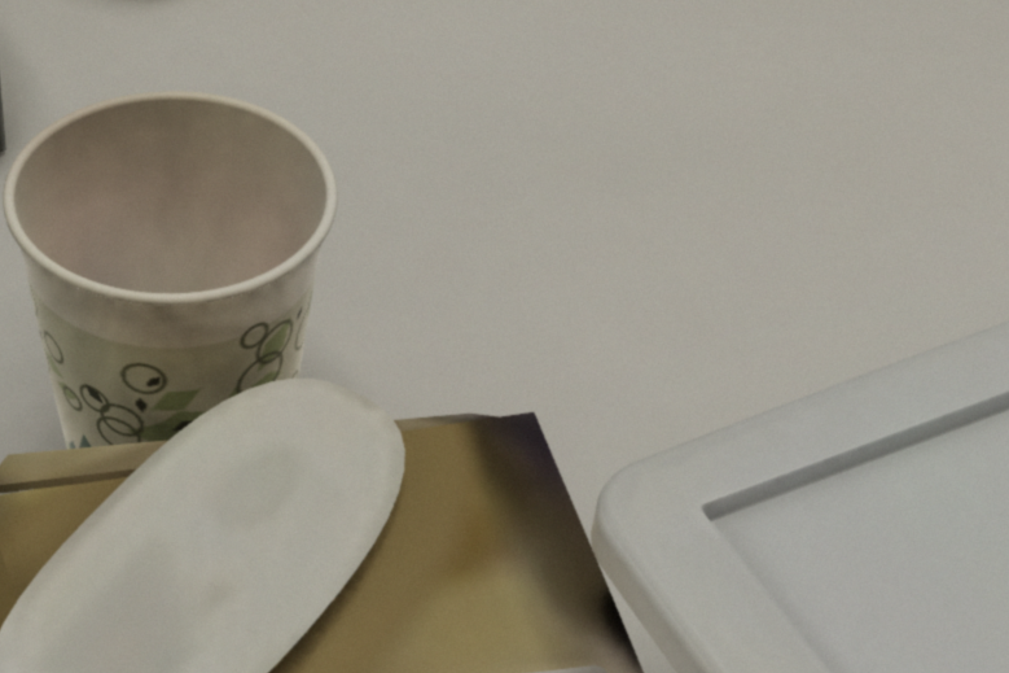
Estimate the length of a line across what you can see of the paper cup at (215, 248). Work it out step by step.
Real size ≈ 8.3 cm
Opposite edges: (31, 298), (334, 217)
Size in the image = √((334 − 31)² + (298 − 217)²) = 314 px
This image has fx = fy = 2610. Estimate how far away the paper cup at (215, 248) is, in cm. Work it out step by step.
Depth = focal length × real size ÷ size in the image = 2610 × 8.3 ÷ 314 = 69.0 cm
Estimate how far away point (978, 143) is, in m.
0.905
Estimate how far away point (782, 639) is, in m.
0.583
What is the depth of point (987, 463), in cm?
63.3
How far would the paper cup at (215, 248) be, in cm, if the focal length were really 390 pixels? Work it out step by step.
Depth = focal length × real size ÷ size in the image = 390 × 8.3 ÷ 314 = 10.3 cm
